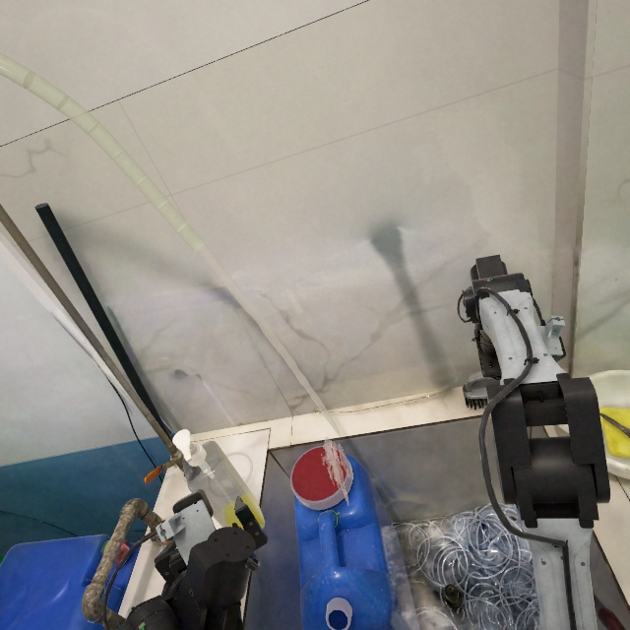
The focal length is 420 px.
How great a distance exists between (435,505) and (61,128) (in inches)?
44.97

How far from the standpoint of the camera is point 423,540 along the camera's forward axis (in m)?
1.08

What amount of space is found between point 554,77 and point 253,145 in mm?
429

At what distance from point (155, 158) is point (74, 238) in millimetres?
231

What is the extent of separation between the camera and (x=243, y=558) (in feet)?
1.55

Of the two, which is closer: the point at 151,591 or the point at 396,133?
the point at 396,133

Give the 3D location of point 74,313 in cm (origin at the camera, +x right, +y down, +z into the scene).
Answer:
(-40.8, -0.2, 71.8)

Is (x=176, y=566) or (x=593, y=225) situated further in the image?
(x=593, y=225)

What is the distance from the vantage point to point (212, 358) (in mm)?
936

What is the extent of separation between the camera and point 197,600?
0.46 m

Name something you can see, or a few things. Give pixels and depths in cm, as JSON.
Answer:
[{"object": "metal pipe", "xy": [29, 252], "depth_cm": 64.7}, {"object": "small whitish collar", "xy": [342, 602], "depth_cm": 68.7}, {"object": "yellow sponge", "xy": [614, 434], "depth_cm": 75.2}, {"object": "translucent hose", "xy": [93, 127], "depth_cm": 46.6}]

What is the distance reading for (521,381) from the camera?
0.41 metres

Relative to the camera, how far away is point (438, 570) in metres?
1.01

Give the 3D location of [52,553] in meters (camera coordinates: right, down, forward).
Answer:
(-0.550, 0.500, 0.888)

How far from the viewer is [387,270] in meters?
0.78

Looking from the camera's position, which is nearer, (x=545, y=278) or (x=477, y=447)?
(x=545, y=278)

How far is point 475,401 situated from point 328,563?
0.43 meters

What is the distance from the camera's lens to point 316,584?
0.71 m
